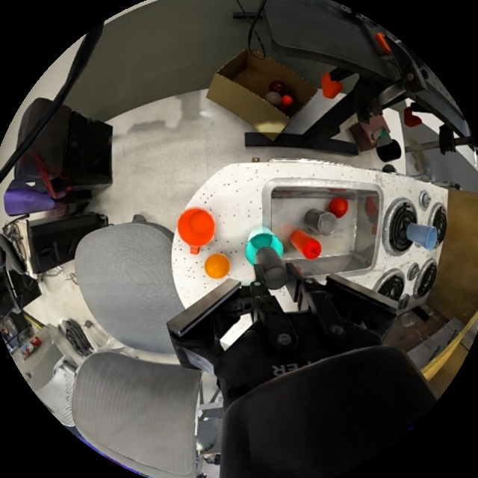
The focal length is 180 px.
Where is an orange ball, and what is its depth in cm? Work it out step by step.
Location: (219, 262)
Opposite edges: (216, 253), (216, 279)
Size in pixels = 279 - 253 = 26 px
Physical size ≈ 4.0 cm
Depth = focal length × physical size / size in pixels = 180 × 4.0 / 26 = 27.7 cm
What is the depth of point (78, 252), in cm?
40.7
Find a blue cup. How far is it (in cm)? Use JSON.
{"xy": [416, 230], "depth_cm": 22.8}
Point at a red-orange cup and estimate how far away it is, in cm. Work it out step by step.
Location: (195, 219)
Opposite edges: (180, 214), (209, 241)
Size in pixels = √((209 - 180)² + (241 - 214)²) = 40 px
Physical size ≈ 5.7 cm
Depth = focal length × physical size / size in pixels = 180 × 5.7 / 40 = 25.6 cm
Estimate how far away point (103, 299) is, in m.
0.432
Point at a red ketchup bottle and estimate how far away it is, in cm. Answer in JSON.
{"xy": [301, 241], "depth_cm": 28.8}
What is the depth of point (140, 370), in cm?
41.5
